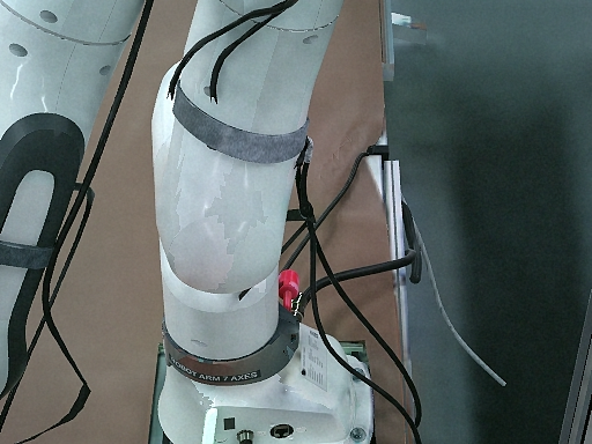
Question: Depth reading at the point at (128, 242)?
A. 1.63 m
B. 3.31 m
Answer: A. 1.63 m

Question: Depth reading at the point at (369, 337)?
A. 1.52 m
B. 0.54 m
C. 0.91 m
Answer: A. 1.52 m

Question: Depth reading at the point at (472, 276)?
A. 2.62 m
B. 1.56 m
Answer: A. 2.62 m

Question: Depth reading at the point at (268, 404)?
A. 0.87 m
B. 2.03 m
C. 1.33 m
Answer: C. 1.33 m

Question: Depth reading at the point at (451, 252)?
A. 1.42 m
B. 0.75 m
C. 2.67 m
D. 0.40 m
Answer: C. 2.67 m

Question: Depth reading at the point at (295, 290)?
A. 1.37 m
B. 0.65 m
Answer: A. 1.37 m

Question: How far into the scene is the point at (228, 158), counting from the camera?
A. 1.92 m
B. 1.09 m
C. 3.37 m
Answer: B. 1.09 m

